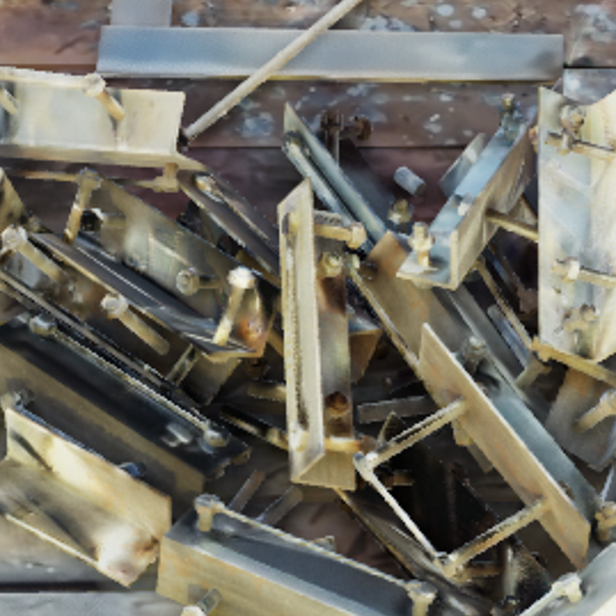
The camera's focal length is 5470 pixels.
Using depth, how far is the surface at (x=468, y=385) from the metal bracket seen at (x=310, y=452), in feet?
0.3 feet.
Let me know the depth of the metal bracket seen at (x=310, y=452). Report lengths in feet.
9.8 feet.
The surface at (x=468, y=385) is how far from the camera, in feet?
9.8 feet.
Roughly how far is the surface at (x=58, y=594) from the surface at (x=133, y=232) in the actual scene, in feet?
0.8 feet.
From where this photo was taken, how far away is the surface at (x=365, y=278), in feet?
10.3 feet.
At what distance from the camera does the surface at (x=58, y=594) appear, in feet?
9.9 feet.
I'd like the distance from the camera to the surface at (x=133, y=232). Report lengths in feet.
10.3 feet.
